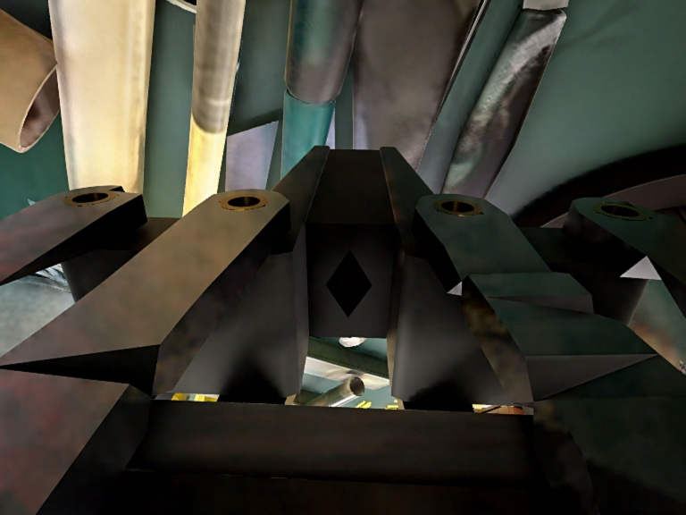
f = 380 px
What is the true 3D distance from the dark handled knife @ <515, 67> to pixel <627, 185>?
approx. 0.095m

How far is it from pixel <346, 275> over to pixel <560, 190>?
approx. 0.206m

Depth-wise, which is further back, the dark handled knife @ <515, 67> or pixel <243, 121>?
pixel <243, 121>

